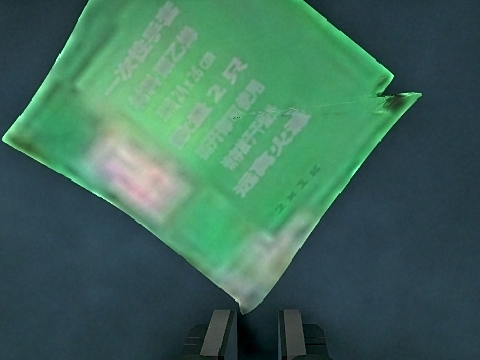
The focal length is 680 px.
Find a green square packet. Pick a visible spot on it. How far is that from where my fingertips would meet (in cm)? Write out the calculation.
Where the fingertips would meet: at (257, 346), depth ≈ 21.3 cm
Green square packet: at (266, 119), depth ≈ 20.0 cm
Forward = object depth - fingertip depth = 20.0 - 21.3 = -1.3 cm
Right of the fingertips ≈ 0.3 cm
Down from the fingertips ≈ -7.0 cm
Straight-line distance = sqrt(forward^2 + right^2 + down^2) = sqrt((-1.3)^2 + 0.3^2 + (-7.0)^2) = 7.1 cm
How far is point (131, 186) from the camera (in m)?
0.206
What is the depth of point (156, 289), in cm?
21.7
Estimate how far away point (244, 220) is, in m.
0.208
